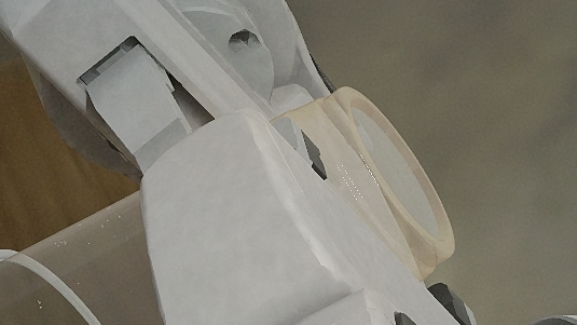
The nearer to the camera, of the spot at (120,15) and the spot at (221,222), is the spot at (221,222).
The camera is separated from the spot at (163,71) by 0.92 m.
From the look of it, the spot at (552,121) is 1.47 m from the camera.
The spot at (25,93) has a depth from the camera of 1.31 m.
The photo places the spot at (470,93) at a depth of 1.44 m.
